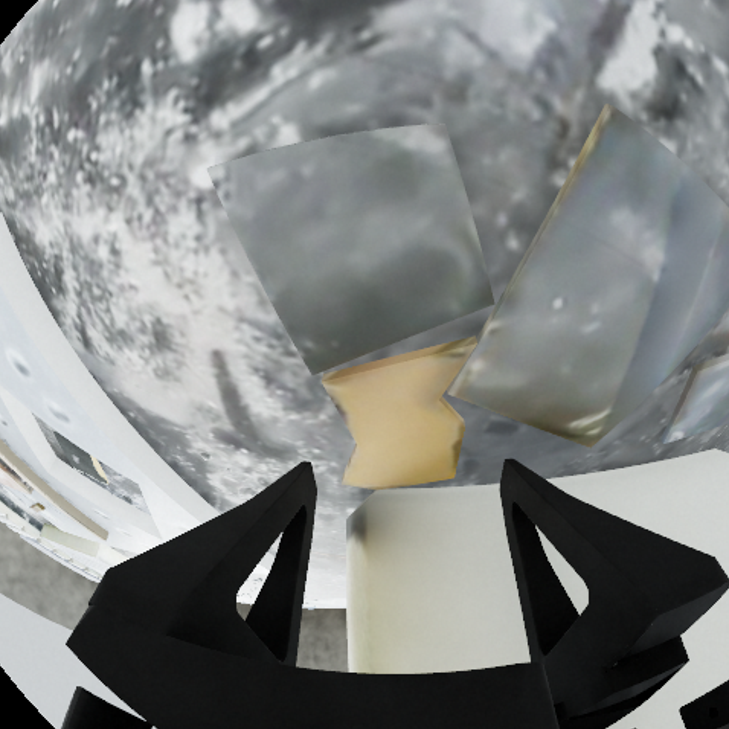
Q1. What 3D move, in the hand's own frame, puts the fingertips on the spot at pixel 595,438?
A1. 6.9 centimeters to the right, 0.6 centimeters up and 0.7 centimeters forward.

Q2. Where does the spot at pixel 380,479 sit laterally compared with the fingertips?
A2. 1.0 centimeters to the left.

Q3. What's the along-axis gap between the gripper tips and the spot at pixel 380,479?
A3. 1.0 centimeters.

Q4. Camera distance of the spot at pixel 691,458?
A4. 14.1 centimeters.

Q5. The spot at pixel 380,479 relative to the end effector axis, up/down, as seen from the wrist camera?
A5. 1.1 centimeters down.

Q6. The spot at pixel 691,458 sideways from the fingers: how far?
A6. 14.4 centimeters to the right.

